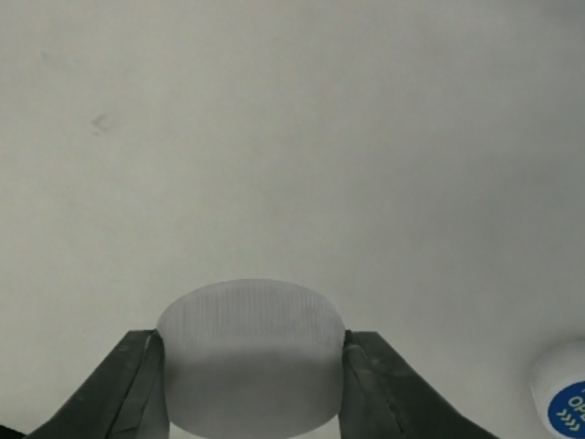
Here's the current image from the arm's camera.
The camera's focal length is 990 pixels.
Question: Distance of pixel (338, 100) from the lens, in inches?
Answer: It's roughly 11.0 in from the lens.

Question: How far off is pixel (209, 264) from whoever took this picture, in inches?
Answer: Its depth is about 12.2 in.

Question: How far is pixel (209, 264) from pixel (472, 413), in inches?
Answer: Roughly 4.2 in.

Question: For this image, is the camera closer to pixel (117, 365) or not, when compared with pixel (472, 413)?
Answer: Yes.

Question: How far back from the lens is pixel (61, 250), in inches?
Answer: 12.2 in or so.

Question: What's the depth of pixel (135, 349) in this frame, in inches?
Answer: It's roughly 5.3 in from the lens.

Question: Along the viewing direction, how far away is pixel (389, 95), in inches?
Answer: I'd estimate 11.0 in.

